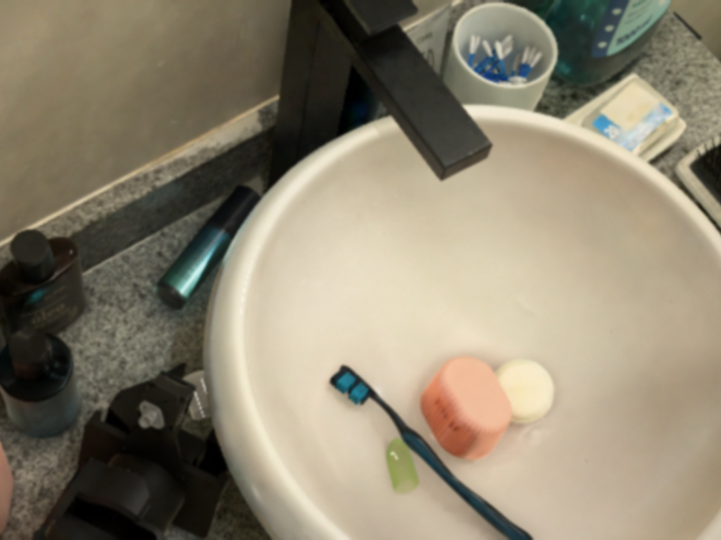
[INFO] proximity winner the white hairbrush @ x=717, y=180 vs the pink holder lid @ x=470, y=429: The pink holder lid
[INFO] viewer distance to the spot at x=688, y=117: 1080 millimeters
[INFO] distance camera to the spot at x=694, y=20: 1460 millimeters
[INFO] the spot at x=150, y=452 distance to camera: 795 millimeters
